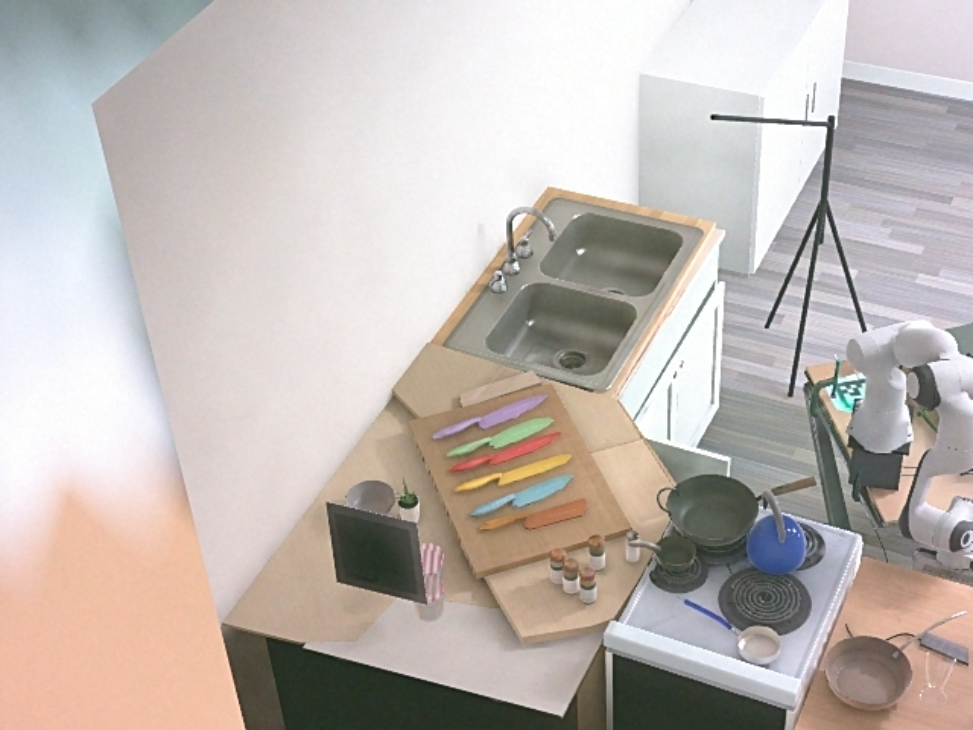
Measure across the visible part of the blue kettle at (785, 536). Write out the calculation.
Real size ~ 14.0 cm
Edges: (752, 526), (805, 543)
Size in the image = sqrt((805 - 752)**2 + (543 - 526)**2) = 56 px
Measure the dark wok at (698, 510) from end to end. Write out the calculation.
Real size ~ 26.0 cm
Edges: (662, 510), (758, 510)
Size in the image = 758 - 662 = 96 px
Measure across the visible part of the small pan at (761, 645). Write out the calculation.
Real size ~ 10.3 cm
Edges: (738, 645), (781, 645)
Size in the image = 781 - 738 = 43 px
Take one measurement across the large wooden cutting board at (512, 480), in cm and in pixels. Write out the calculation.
Real size ~ 45.5 cm
Edges: (445, 510), (587, 447)
Size in the image = sqrt((587 - 445)**2 + (510 - 447)**2) = 155 px
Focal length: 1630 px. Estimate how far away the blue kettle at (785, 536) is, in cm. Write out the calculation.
Distance = focal length * real size / size in the image = 1630 * 14.0 / 56 = 407.5 cm
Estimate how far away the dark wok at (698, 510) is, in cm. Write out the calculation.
Distance = focal length * real size / size in the image = 1630 * 26.0 / 96 = 441.5 cm
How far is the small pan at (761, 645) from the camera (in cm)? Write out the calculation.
Distance = focal length * real size / size in the image = 1630 * 10.3 / 43 = 390.4 cm
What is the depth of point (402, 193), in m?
4.654
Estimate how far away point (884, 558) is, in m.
5.495
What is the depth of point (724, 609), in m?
4.148
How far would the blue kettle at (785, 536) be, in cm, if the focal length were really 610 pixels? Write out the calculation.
Distance = focal length * real size / size in the image = 610 * 14.0 / 56 = 152.5 cm
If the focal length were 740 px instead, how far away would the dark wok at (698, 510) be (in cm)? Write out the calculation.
Distance = focal length * real size / size in the image = 740 * 26.0 / 96 = 200.4 cm
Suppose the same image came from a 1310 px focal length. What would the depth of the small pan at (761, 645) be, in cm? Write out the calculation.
Distance = focal length * real size / size in the image = 1310 * 10.3 / 43 = 313.8 cm
